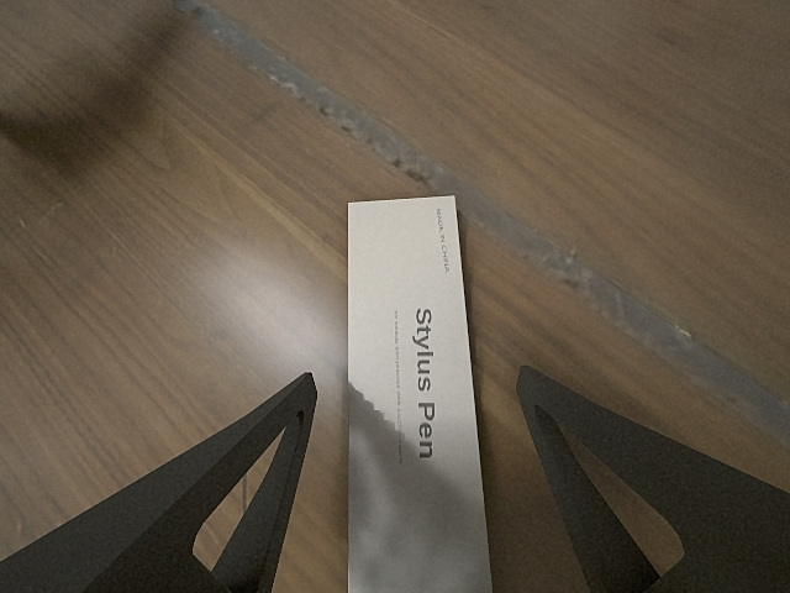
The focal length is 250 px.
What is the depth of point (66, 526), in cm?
4.2
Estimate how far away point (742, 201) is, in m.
0.140
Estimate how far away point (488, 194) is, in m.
0.149
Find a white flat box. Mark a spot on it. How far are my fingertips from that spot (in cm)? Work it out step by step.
Where the fingertips would meet: pixel (414, 380), depth: about 10.7 cm
White flat box: pixel (399, 315), depth: about 12.3 cm
Forward = object depth - fingertip depth = 12.3 - 10.7 = 1.6 cm
Right of the fingertips: about -0.6 cm
Down from the fingertips: about -2.6 cm
Distance = sqrt(forward^2 + right^2 + down^2) = sqrt(1.6^2 + (-0.6)^2 + (-2.6)^2) = 3.1 cm
